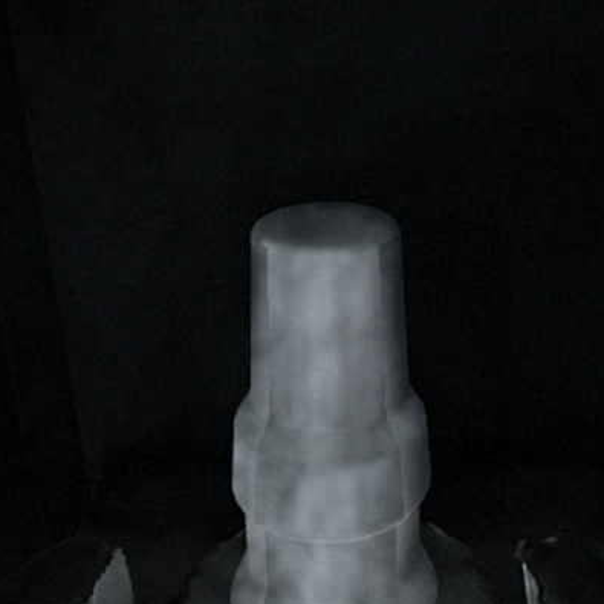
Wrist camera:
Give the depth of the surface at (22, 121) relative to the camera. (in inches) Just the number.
3.9
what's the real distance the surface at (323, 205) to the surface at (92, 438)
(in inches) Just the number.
2.4
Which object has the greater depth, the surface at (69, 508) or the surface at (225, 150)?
surface at (69, 508)
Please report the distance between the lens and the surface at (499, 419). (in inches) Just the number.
4.4
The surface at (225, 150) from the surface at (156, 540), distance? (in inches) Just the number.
1.6
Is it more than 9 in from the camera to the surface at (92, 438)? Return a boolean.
false
